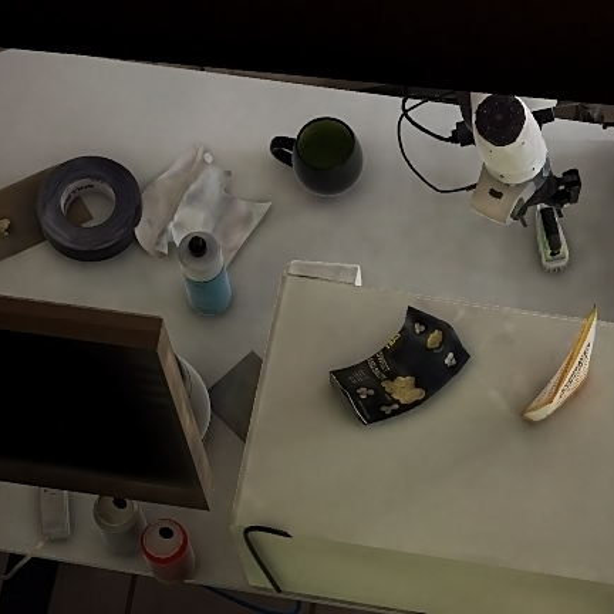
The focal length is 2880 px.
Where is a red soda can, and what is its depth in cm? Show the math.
Pixel: (179, 564)
Endpoints: (146, 560), (190, 542)
Size in pixels = sqrt((190 - 146)^2 + (560 - 542)^2) = 48 px
True size: about 6.5 cm
Distance = focal length * true size / size in pixels = 2880 * 6.5 / 48 = 390.0 cm
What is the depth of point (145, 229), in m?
4.287
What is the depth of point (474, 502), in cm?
378.6
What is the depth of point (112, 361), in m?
3.228
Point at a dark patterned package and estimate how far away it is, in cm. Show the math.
Pixel: (377, 378)
Endpoints: (349, 410), (450, 326)
Size in pixels = sqrt((450 - 349)^2 + (410 - 326)^2) = 131 px
True size: about 17.5 cm
Distance = focal length * true size / size in pixels = 2880 * 17.5 / 131 = 384.7 cm
